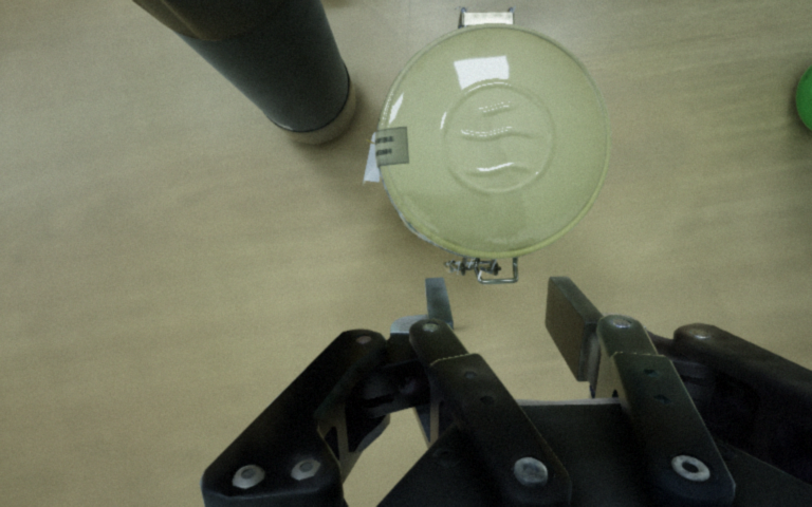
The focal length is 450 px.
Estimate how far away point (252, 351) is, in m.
0.346
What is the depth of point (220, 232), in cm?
34.4
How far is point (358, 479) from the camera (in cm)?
34.9
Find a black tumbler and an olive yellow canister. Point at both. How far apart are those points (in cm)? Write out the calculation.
Black tumbler: at (303, 107), depth ≈ 25.9 cm
Olive yellow canister: at (503, 95), depth ≈ 17.1 cm
Gap in the image plane ≈ 10.0 cm
Depth gap = 25.9 − 17.1 = 8.8 cm
Total distance = √(gap in the image plane² + depth gap²) = √(10.0² + 8.8²) = 13.3 cm
